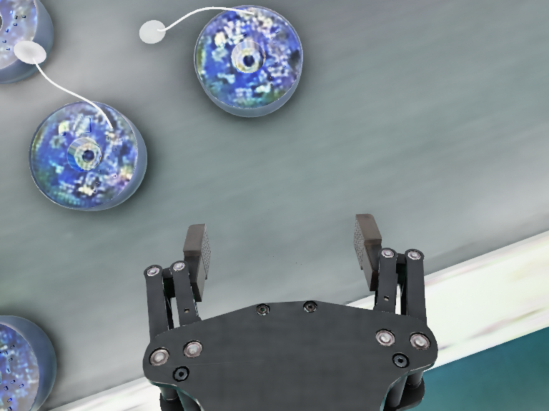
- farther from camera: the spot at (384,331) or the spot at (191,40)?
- the spot at (191,40)
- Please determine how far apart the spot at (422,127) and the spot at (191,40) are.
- ~16.0 cm
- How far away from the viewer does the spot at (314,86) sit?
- ~24.2 cm
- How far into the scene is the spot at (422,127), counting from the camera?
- ~23.9 cm
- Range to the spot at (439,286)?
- ~21.9 cm
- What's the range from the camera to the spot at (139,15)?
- ~24.6 cm
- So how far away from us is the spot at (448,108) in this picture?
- ~24.0 cm
